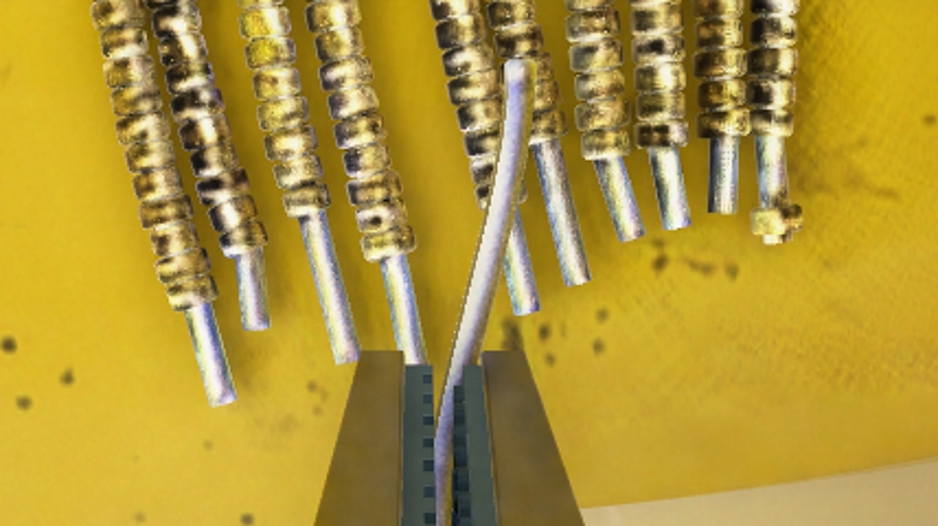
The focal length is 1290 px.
What's the distance between the gripper's fingertips and the ringed rod at x=189, y=97? ~58 millimetres.
